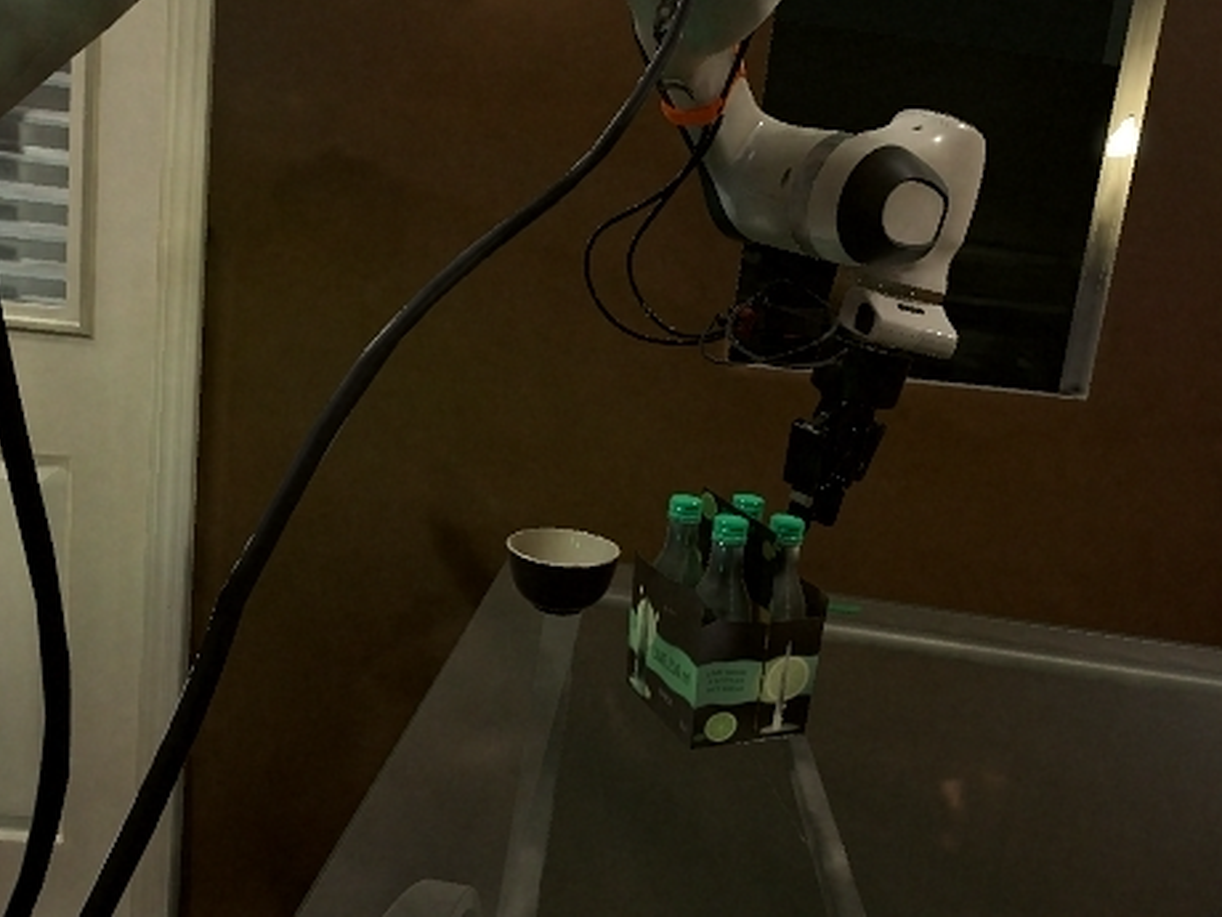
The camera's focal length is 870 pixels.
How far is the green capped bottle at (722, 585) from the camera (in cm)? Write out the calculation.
True size ≈ 5.7 cm
Edges: (718, 539), (725, 619)
Apparent size = √((725 − 718)² + (619 − 539)²) = 80 px
Depth = focal length × true size ÷ apparent size = 870 × 5.7 ÷ 80 = 62.0 cm
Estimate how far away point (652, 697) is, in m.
0.689
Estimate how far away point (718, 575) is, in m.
0.641
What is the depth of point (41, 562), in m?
0.144
